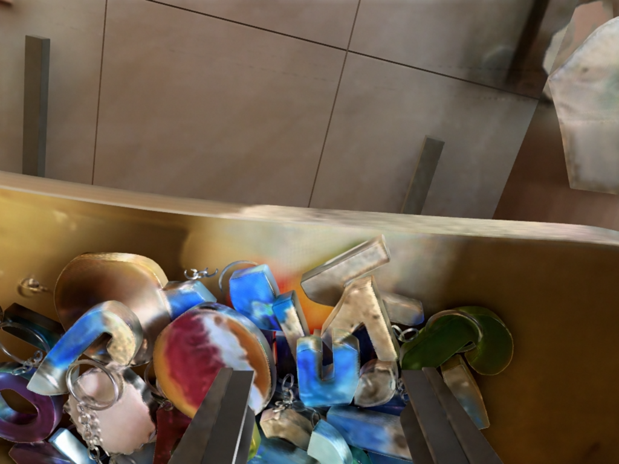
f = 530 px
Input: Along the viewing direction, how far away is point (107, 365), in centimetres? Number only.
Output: 23.6
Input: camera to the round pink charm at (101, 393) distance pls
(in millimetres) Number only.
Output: 238
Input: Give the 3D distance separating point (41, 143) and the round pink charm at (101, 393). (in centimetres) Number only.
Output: 84.7
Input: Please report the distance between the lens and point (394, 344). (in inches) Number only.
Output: 8.4
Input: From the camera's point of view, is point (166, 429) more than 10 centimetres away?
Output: yep
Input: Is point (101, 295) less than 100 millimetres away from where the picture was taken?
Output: nope
